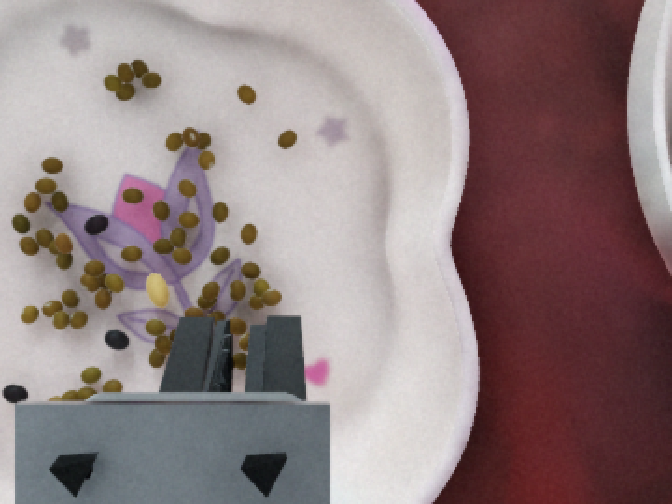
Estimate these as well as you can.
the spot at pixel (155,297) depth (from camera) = 216 mm
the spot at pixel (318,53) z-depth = 220 mm
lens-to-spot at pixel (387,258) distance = 220 mm
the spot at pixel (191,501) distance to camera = 84 mm
